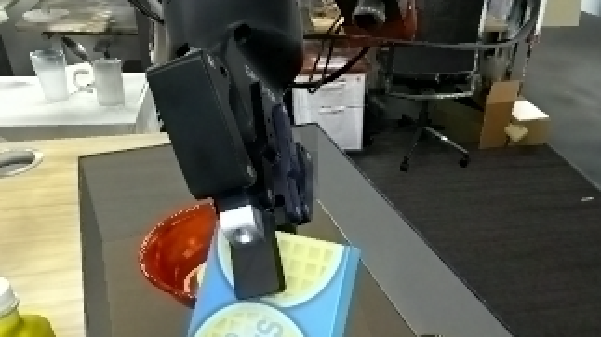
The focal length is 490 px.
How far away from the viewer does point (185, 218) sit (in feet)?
1.861

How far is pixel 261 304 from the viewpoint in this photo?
221 mm

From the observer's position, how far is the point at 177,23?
0.259m

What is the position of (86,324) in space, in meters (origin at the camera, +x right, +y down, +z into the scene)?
(-0.142, 0.108, 0.344)

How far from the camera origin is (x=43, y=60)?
42.48 inches

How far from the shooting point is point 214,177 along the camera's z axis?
21.0cm

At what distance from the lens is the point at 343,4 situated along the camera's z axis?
30.5 cm

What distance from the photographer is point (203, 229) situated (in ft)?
1.904

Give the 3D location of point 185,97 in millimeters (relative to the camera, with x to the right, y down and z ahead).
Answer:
(-45, -28, 207)

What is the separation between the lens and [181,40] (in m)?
0.254

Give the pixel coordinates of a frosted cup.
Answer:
[56, 84]
